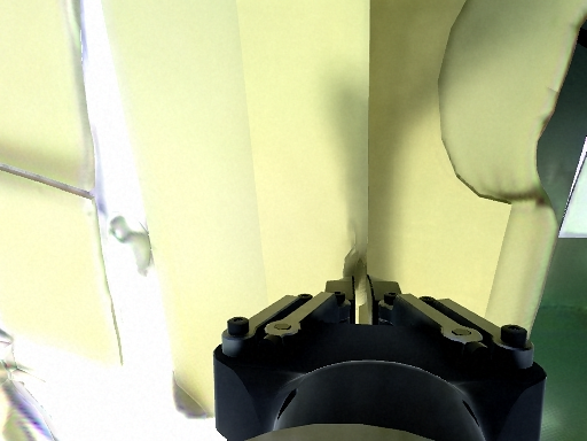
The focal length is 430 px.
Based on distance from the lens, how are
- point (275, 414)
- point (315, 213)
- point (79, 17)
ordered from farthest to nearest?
1. point (79, 17)
2. point (315, 213)
3. point (275, 414)

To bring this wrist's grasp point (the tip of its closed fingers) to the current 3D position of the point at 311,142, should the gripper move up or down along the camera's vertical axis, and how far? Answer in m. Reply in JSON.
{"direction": "up", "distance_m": 0.072}

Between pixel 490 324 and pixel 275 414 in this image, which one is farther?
pixel 490 324

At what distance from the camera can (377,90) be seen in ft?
1.009

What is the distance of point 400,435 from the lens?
5.0 cm

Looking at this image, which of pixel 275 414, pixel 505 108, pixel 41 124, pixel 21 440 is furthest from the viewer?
pixel 21 440

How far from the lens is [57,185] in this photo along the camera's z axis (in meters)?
0.474

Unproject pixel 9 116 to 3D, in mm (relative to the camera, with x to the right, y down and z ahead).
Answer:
(-278, -102, 421)

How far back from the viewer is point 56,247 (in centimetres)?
52.0

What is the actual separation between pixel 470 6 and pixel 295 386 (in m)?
0.264

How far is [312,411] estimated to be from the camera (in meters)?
0.084

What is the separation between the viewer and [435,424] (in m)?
0.076

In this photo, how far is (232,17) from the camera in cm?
31.4

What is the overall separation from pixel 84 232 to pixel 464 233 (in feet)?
1.325

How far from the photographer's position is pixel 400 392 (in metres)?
0.083

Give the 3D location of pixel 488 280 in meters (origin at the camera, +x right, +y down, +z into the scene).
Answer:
(0.166, 0.051, 0.366)

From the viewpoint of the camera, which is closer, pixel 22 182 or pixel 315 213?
pixel 315 213

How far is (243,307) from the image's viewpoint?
0.480m

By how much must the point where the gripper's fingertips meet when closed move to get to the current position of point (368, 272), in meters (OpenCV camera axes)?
(0.033, 0.016, 0.161)

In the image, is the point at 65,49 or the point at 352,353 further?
the point at 65,49

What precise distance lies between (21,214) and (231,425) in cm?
49.3

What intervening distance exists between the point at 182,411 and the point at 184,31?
50.0cm

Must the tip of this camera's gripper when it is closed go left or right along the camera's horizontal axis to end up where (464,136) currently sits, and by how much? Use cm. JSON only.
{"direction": "right", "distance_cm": 8.7}

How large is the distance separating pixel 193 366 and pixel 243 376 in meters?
0.498

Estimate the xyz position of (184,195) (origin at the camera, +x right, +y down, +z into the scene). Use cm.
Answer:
(-10.7, -2.4, 41.9)

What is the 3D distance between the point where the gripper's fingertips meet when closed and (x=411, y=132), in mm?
135
